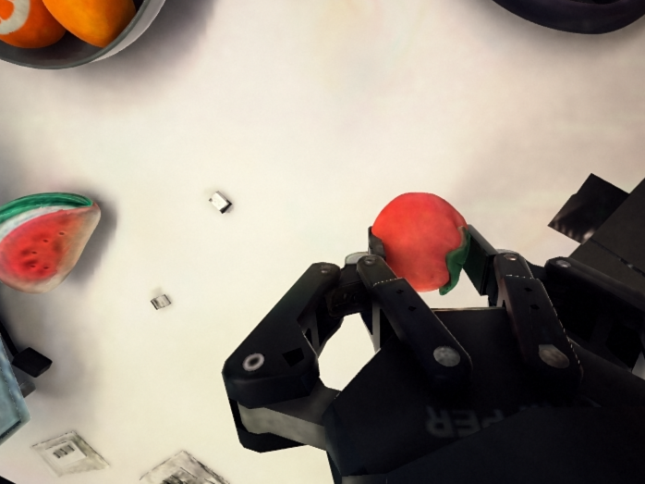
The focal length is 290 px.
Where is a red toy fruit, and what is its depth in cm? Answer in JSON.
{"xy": [412, 235], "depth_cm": 13.8}
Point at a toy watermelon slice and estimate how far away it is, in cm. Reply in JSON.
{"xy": [24, 259], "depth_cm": 27.3}
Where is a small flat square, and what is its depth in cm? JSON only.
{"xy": [69, 452], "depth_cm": 45.3}
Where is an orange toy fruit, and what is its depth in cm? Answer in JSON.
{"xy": [89, 12], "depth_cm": 19.9}
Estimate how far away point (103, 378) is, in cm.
39.3
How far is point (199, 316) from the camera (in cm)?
33.4
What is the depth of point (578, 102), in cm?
21.5
